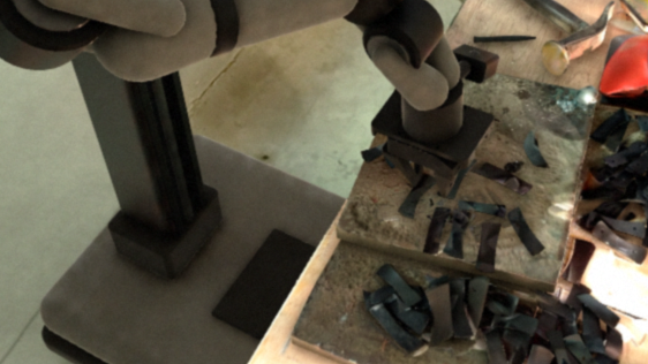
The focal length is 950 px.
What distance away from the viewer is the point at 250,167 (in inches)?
69.90

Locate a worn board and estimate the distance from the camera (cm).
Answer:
(362,225), 99.8 cm

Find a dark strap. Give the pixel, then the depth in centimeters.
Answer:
(477, 309), 93.3 centimeters

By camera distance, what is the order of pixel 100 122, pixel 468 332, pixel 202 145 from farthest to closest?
pixel 202 145
pixel 100 122
pixel 468 332

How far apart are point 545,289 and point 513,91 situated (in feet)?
0.855

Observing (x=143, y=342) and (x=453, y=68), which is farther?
(x=143, y=342)

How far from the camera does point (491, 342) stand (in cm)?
91.8

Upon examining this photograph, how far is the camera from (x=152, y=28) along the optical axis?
0.665m

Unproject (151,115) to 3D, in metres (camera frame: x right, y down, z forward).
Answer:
(-0.246, -0.094, 1.354)

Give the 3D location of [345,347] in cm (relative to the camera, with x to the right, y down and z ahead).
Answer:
(2.1, 16.0, 93.0)

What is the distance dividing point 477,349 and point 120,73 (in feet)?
1.465

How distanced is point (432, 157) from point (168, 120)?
0.605 meters

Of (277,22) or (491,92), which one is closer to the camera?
(277,22)

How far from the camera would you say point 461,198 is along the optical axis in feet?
3.329

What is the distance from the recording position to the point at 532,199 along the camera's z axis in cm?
101.0

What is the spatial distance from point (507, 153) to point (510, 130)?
0.112ft

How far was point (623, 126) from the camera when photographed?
1089 millimetres

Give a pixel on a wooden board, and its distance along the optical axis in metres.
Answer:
(334, 298), 0.964 metres

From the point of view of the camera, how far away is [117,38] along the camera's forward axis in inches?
26.40

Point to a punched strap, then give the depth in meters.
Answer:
(632, 249), 1.002 meters

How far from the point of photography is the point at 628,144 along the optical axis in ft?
3.523
